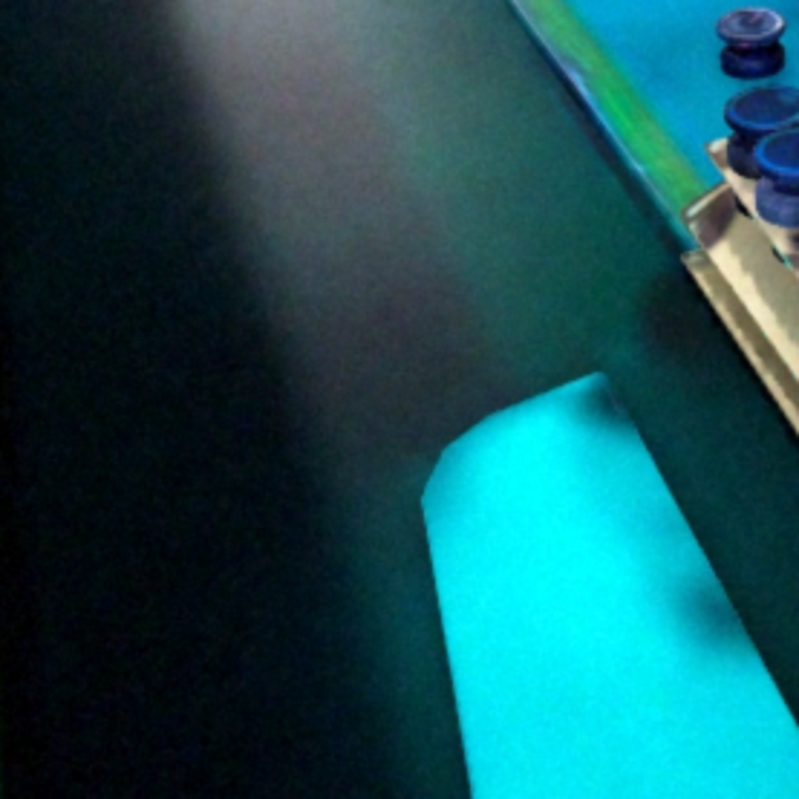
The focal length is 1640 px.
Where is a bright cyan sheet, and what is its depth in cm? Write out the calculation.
Position in the image: (546, 589)
Edges: (459, 717), (716, 577)
Size in the image = √((716 − 459)² + (717 − 577)²) = 293 px
Actual size ≈ 17.2 cm
Depth = focal length × actual size ÷ size in the image = 1640 × 17.2 ÷ 293 = 96.3 cm
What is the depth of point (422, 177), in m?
1.40
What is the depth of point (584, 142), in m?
1.42
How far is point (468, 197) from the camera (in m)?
1.37
